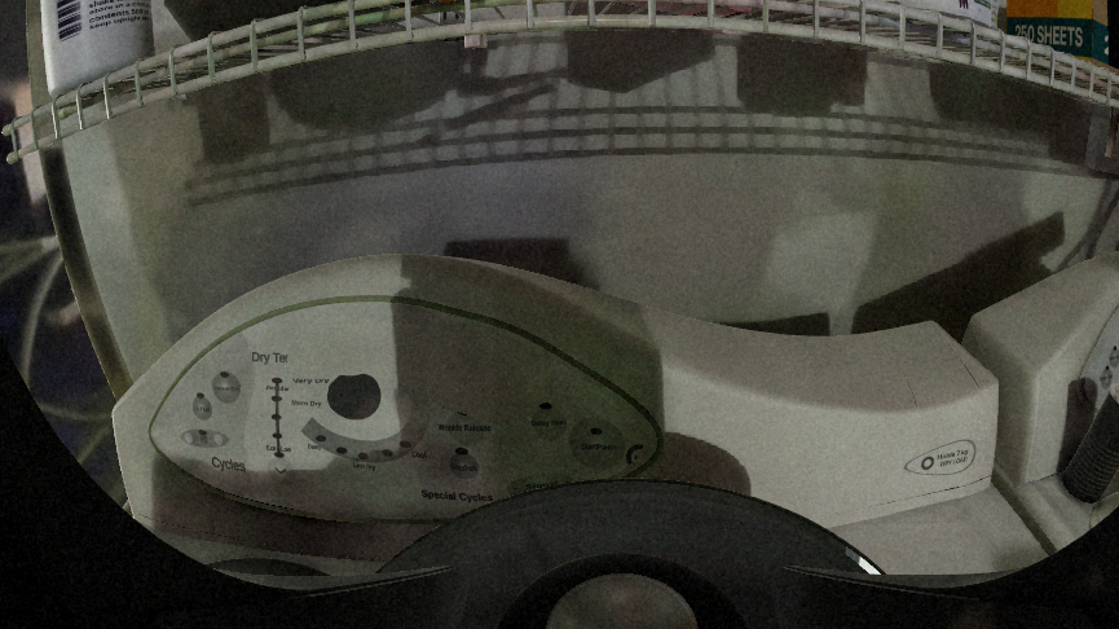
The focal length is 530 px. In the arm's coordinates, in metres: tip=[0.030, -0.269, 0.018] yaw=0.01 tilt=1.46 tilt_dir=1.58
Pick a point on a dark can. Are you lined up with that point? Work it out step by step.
Dark can: pixel (1086, 471)
Spot straight below the gripper: (619, 597)
Gap right in the picture ≈ 0.352 m
Gap up in the picture ≈ 0.122 m
Picture right, in the arm's axes = (cos(yaw), sin(yaw)) = (cos(0.01), sin(0.01)) = (1.000, 0.010)
Picture up, in the arm's axes = (-sin(yaw), cos(yaw)) = (-0.010, 1.000)
Move = gap right × picture right + gap up × picture up = 0.352 × (1.000, 0.010) + 0.122 × (-0.010, 1.000) = (0.351, 0.126) m
New position = tip + move = (0.030, -0.269) + (0.351, 0.126) = (0.381, -0.143) m
Length of the move = √(0.351² + 0.126²) = 0.373 m
Lined up (within 0.02 m)? 0.373 ≥ 0.02, so no
